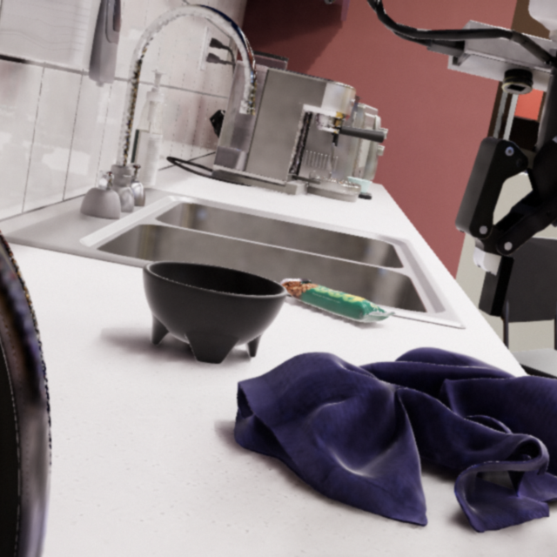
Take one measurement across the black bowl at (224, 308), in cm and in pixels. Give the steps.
Actual span: about 10.1 cm
Edges: (147, 303), (271, 324)
Span in pixels = sqrt((271 - 147)^2 + (324 - 303)^2) = 126 px
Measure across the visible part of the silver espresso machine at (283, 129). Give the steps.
Actual span: about 30.1 cm
Edges: (270, 189), (297, 72)
Span in pixels = sqrt((297 - 270)^2 + (189 - 72)^2) = 120 px
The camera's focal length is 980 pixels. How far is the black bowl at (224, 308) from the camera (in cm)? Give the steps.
Depth = focal length * actual span / span in pixels = 980 * 10.1 / 126 = 78.6 cm
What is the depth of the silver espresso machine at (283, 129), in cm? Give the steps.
Depth = focal length * actual span / span in pixels = 980 * 30.1 / 120 = 245.8 cm
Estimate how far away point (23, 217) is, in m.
1.310
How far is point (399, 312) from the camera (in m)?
1.164
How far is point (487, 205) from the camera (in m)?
0.566
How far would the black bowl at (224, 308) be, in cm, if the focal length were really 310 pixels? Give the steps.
Depth = focal length * actual span / span in pixels = 310 * 10.1 / 126 = 24.8 cm
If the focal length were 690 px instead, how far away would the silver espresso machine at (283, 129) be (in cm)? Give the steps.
Depth = focal length * actual span / span in pixels = 690 * 30.1 / 120 = 173.1 cm
